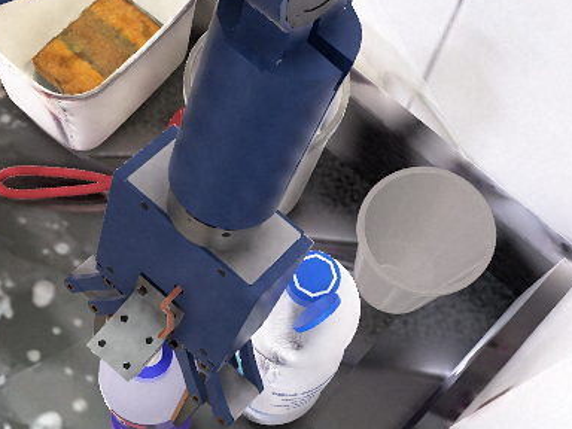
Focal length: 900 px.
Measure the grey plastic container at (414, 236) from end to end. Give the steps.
Actual size ≈ 9.9 cm
Edge pixels: (357, 240), (495, 240)
Size in the image = 495 − 357 = 138 px
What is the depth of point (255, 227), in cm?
36.4
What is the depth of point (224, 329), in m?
0.401
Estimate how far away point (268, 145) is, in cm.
30.2
